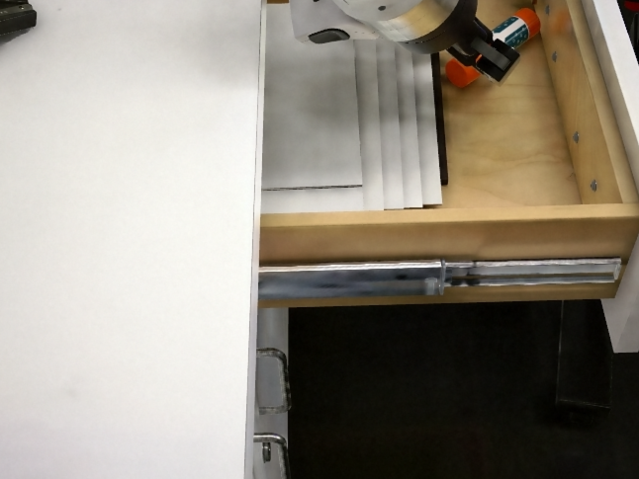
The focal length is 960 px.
(1) how far away is the spot at pixel (571,465) from the camera in this shot
Answer in cm.
Solution: Estimated at 138 cm.
(2) Am I right that the spot at pixel (11,428) is closer to the camera than the spot at pixel (293,369), or not? Reply YES or NO.
Solution: YES
(3) Tell me the distance from the viewpoint to the spot at pixel (132,282). Answer in cm.
Solution: It's about 54 cm away.
